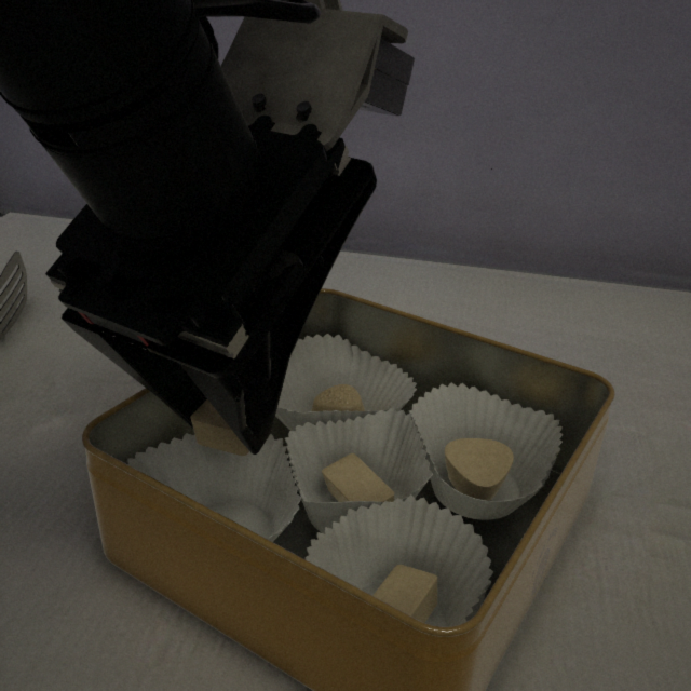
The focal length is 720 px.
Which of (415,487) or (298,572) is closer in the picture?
(298,572)

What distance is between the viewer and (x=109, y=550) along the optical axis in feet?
1.02

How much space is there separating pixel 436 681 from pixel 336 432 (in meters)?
0.14

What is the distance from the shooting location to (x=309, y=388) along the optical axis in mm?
410

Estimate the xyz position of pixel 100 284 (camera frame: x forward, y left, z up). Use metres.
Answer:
(0.234, 0.079, 0.020)

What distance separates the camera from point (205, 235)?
0.23 meters

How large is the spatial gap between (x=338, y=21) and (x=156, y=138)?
10.1 cm

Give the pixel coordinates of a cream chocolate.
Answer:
(487, 472)

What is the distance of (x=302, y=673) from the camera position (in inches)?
10.39

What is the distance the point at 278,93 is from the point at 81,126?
93 millimetres

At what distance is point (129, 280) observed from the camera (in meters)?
0.24

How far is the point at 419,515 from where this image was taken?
0.985 feet

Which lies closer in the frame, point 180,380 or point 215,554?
point 215,554

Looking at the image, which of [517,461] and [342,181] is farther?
[517,461]

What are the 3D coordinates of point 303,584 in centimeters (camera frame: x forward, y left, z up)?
(24.1, 1.4, -7.9)

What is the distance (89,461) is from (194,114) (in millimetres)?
155

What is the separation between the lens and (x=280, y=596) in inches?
9.88

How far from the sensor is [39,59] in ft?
0.56
